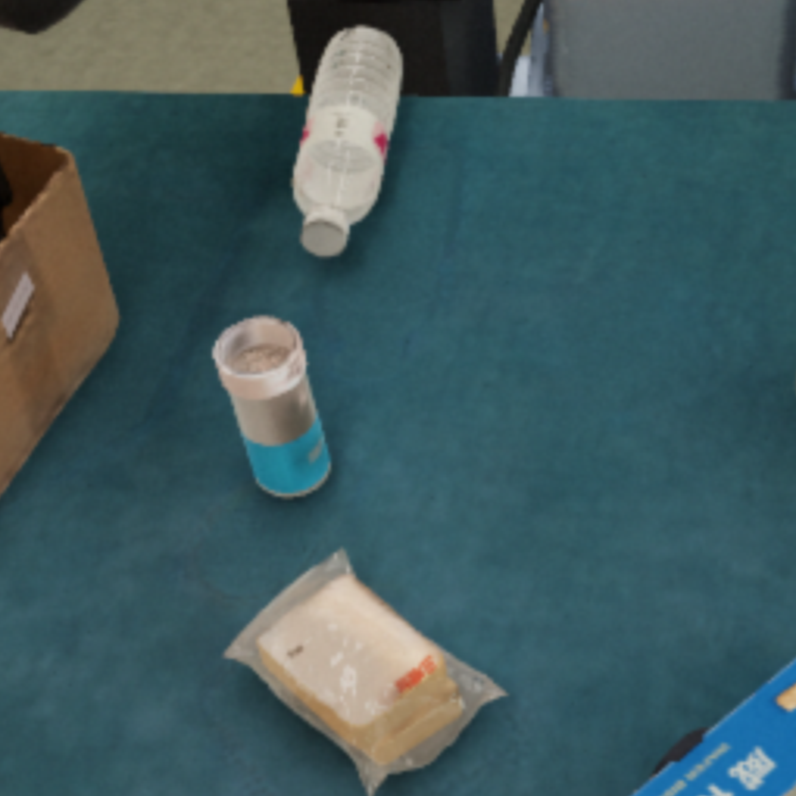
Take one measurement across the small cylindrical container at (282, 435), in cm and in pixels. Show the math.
True span ≈ 4.6 cm
Edges: (247, 448), (320, 427)
Span in the image = sqrt((320 - 247)^2 + (448 - 427)^2) = 76 px
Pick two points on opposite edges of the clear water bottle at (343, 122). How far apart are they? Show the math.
True span ≈ 6.2 cm
Edges: (306, 114), (389, 132)
Span in the image = sqrt((389 - 306)^2 + (132 - 114)^2) = 85 px
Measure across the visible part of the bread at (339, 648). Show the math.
True span ≈ 12.6 cm
Edges: (281, 590), (443, 752)
Span in the image = sqrt((443 - 281)^2 + (752 - 590)^2) = 229 px
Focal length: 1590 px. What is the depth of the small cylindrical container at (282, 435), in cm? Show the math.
Distance = focal length * true span / span in the image = 1590 * 4.6 / 76 = 96.2 cm
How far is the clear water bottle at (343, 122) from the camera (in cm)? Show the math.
Distance = focal length * true span / span in the image = 1590 * 6.2 / 85 = 116.0 cm
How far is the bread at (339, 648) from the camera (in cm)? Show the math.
Distance = focal length * true span / span in the image = 1590 * 12.6 / 229 = 87.5 cm
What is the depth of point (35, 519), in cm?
100.4
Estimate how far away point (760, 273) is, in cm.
102.5
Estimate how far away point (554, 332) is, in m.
1.026
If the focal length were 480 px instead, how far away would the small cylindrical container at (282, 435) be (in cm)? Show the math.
Distance = focal length * true span / span in the image = 480 * 4.6 / 76 = 29.1 cm
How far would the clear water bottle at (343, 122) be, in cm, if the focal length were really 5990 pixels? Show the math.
Distance = focal length * true span / span in the image = 5990 * 6.2 / 85 = 436.9 cm
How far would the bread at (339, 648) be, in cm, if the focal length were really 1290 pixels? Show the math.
Distance = focal length * true span / span in the image = 1290 * 12.6 / 229 = 71.0 cm
